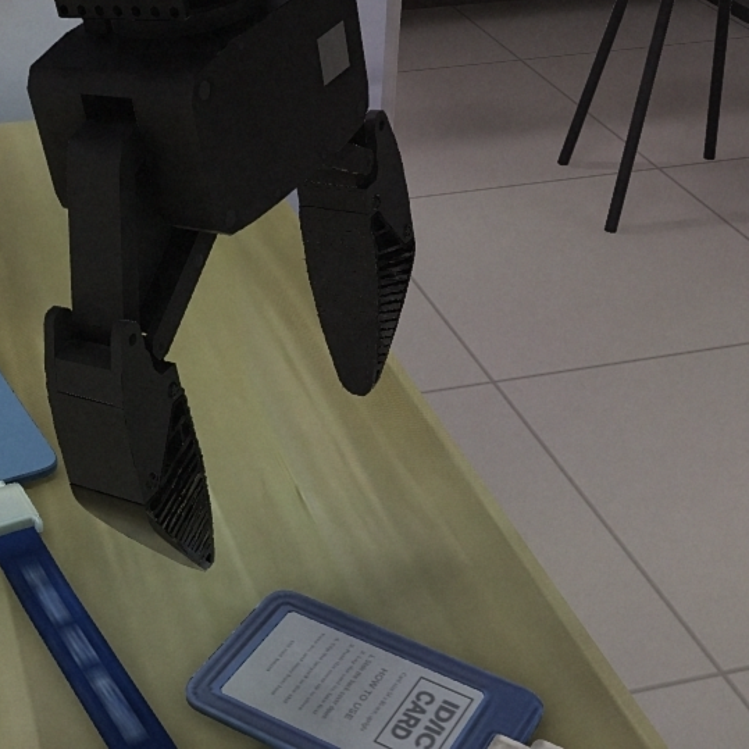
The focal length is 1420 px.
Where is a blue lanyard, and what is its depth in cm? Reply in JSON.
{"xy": [77, 642], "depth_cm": 51.6}
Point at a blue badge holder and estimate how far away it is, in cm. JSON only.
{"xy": [345, 689], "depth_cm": 49.3}
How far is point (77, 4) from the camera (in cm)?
36.6
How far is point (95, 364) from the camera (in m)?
0.36
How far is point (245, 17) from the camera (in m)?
0.36
